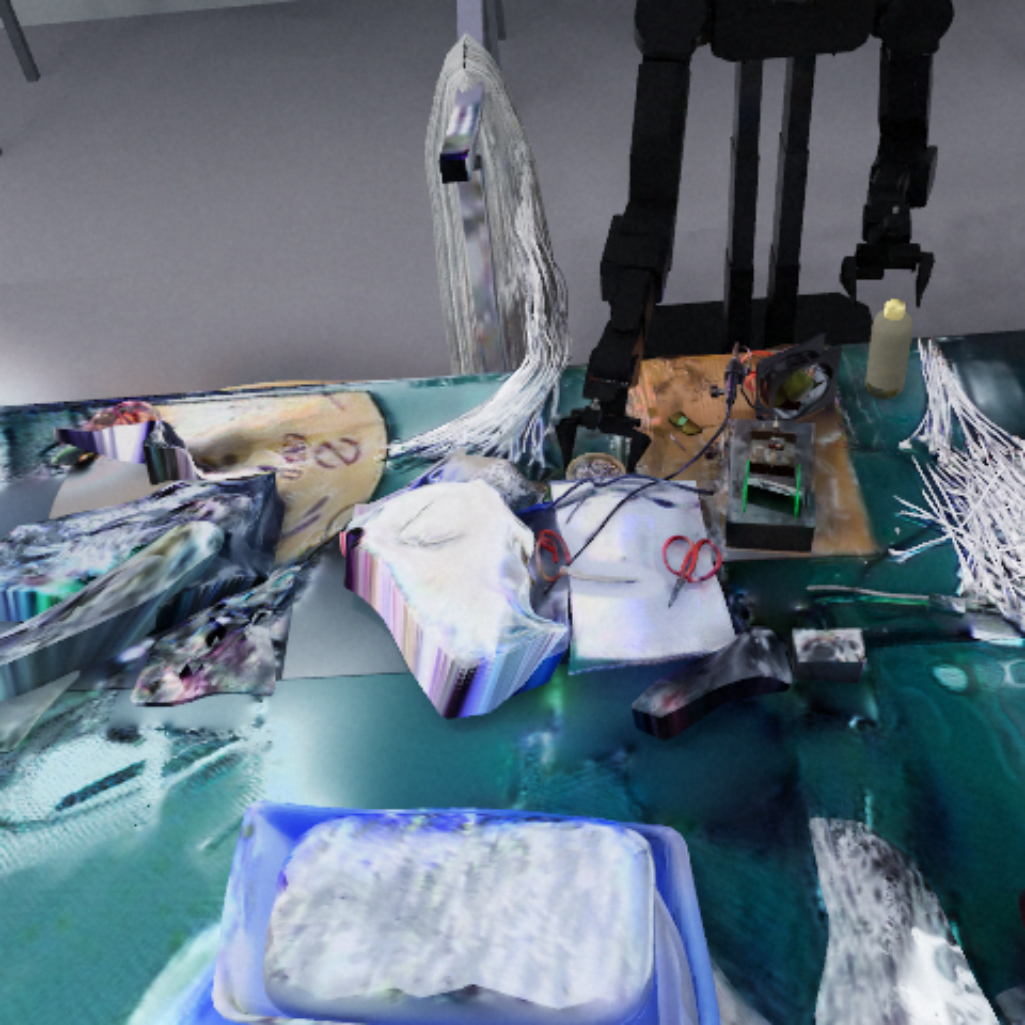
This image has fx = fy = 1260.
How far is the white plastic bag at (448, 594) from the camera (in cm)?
181.4
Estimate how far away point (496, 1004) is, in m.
1.312
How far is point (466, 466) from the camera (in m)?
1.951
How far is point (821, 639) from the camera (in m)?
1.738
